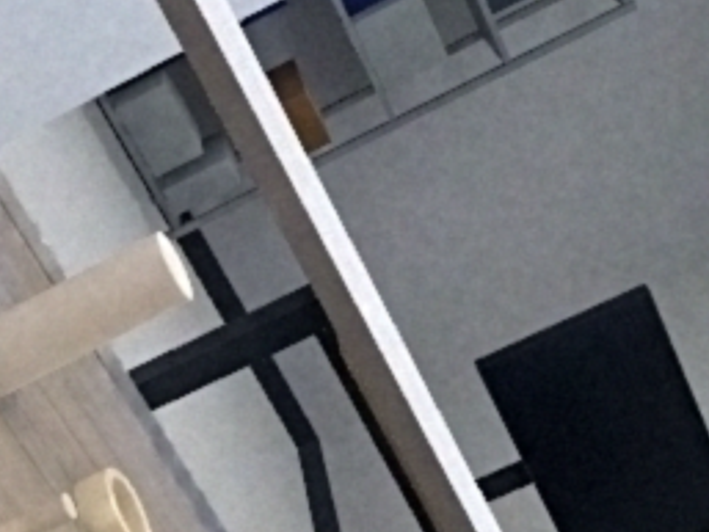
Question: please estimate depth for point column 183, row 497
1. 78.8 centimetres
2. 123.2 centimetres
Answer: 1

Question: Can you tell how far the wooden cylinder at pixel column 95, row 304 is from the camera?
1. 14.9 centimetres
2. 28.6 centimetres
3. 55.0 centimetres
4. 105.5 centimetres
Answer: 3

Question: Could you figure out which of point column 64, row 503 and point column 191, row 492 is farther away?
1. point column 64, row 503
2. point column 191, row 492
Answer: 2

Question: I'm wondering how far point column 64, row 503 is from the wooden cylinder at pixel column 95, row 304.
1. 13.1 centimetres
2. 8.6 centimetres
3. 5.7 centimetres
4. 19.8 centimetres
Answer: 1

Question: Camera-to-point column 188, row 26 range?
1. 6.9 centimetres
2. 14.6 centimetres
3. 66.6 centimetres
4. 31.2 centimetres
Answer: 3

